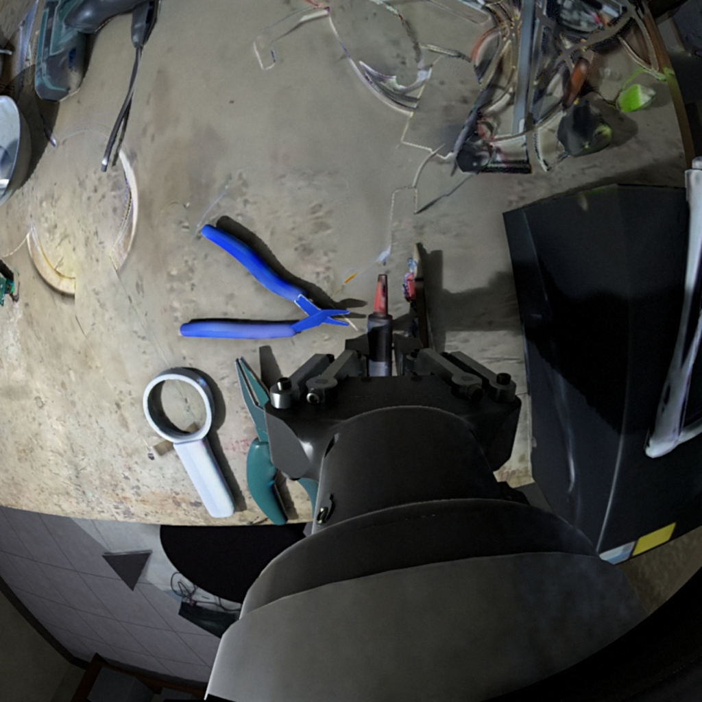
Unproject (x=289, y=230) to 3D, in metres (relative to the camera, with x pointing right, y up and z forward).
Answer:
(-0.041, 0.082, 0.235)

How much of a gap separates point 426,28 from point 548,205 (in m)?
0.170

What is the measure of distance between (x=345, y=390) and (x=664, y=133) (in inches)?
14.08

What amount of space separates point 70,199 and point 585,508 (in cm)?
44.3

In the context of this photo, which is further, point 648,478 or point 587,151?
point 587,151

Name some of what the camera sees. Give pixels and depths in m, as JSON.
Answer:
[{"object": "blue handled pliers", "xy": [273, 330], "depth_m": 0.245}, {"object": "white magnifier", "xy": [169, 410], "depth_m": 0.265}, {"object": "green handled needle nose pliers", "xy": [258, 480], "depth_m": 0.273}]

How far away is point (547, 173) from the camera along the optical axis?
8.61 inches

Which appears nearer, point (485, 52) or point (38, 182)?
point (485, 52)

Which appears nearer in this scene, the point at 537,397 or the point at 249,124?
the point at 249,124

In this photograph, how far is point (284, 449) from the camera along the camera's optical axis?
0.391ft

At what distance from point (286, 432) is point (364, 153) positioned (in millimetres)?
193

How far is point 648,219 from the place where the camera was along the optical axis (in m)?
0.105

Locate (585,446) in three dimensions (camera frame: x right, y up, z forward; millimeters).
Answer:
(134, -54, 173)

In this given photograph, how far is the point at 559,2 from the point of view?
0.557 feet

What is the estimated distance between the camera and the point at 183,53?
0.194 m

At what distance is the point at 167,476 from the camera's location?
295 millimetres

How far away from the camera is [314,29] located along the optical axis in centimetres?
19.1

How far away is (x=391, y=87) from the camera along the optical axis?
0.205m
